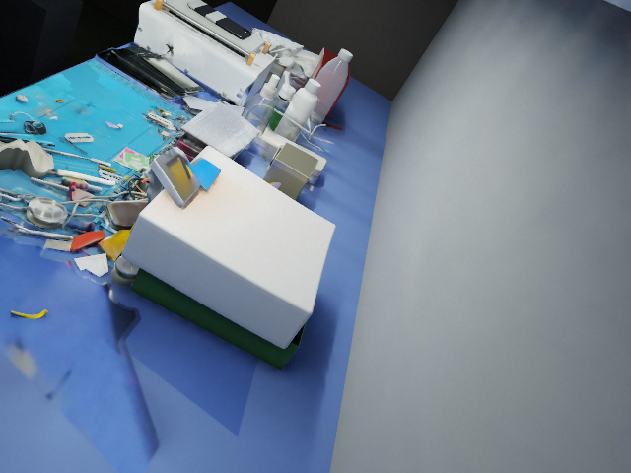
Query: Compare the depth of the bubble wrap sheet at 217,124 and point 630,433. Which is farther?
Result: The bubble wrap sheet at 217,124
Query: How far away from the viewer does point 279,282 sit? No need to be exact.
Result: 63cm
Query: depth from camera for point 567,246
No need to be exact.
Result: 41cm
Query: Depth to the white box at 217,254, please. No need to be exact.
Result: 61cm
